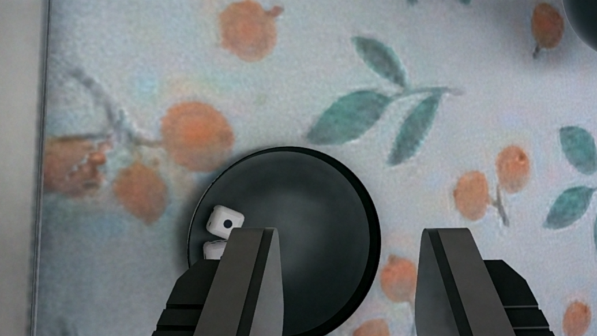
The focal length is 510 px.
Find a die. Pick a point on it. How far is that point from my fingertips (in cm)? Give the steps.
Where the fingertips would meet: at (350, 298), depth ≈ 8.3 cm
Die: at (218, 216), depth ≈ 20.0 cm
Forward = object depth - fingertip depth = 20.0 - 8.3 = 11.7 cm
Right of the fingertips ≈ -4.9 cm
Down from the fingertips ≈ -1.1 cm
Straight-line distance = √(forward² + right² + down²) = √(11.7² + (-4.9)² + (-1.1)²) = 12.7 cm
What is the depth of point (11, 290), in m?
0.148
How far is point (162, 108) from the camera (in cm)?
20.4
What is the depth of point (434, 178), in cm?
25.6
